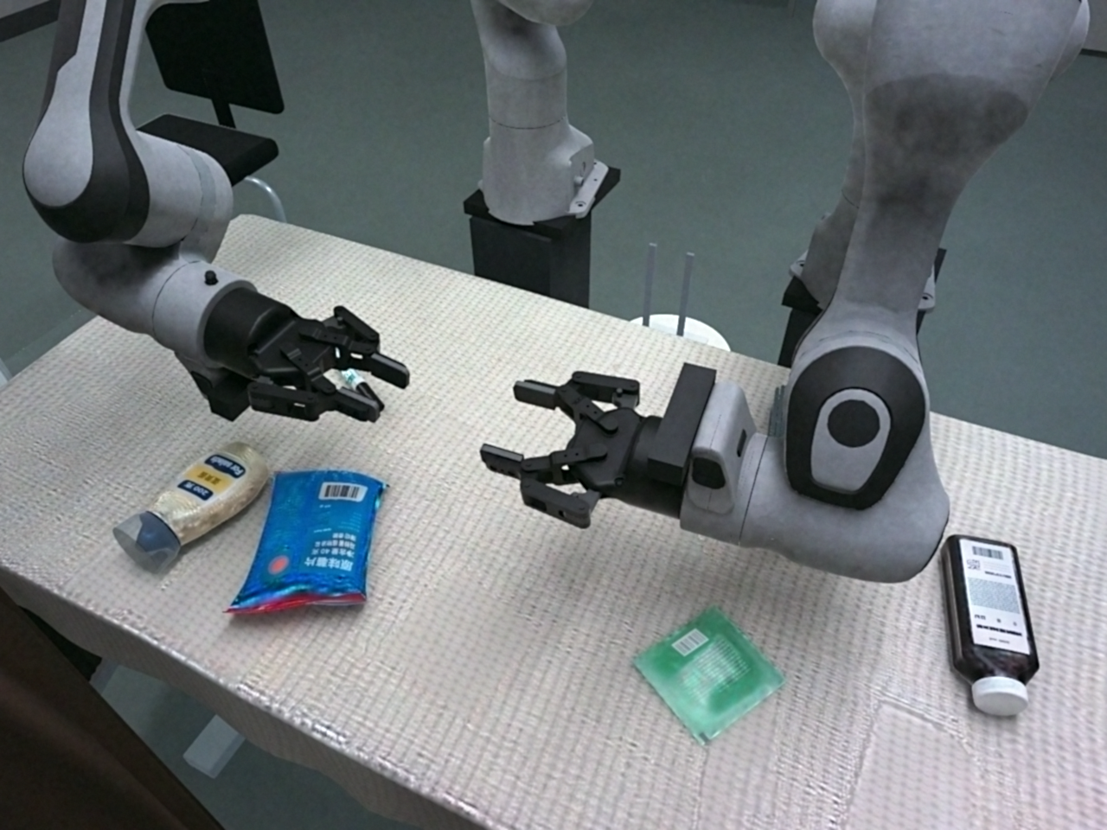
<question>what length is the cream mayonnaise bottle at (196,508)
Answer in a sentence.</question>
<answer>Judging from the image, the cream mayonnaise bottle at (196,508) is about 4.4 inches long.</answer>
